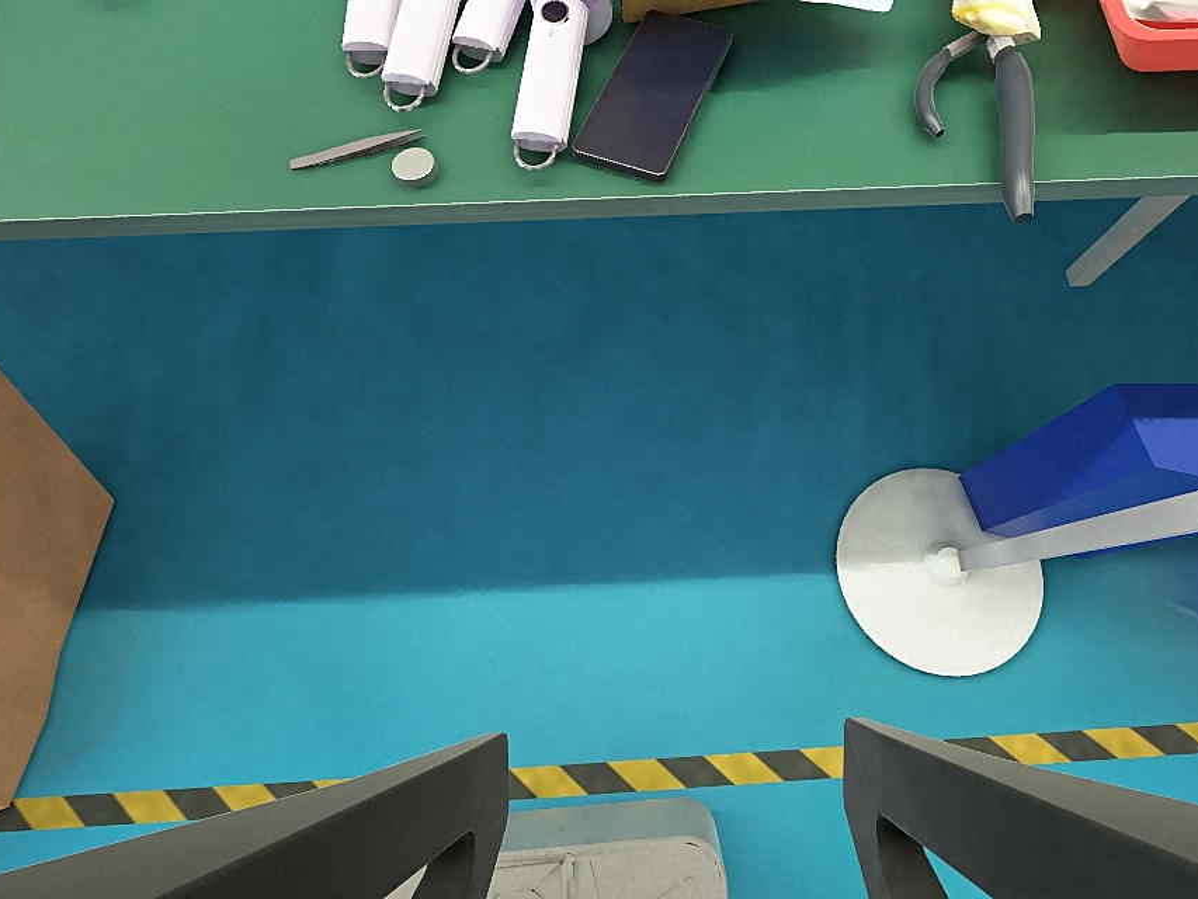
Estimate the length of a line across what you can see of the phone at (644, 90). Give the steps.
True span ~ 7.8 cm
Edges: (610, 74), (697, 115)
Apparent span = sqrt((697 - 610)**2 + (115 - 74)**2) = 96 px
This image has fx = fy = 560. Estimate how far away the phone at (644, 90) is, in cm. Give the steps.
Depth = focal length * true span / apparent span = 560 * 7.8 / 96 = 45.5 cm
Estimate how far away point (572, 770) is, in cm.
92.8
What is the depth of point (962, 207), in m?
1.317
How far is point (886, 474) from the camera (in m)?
1.100
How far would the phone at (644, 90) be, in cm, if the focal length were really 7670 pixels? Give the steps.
Depth = focal length * true span / apparent span = 7670 * 7.8 / 96 = 623.2 cm
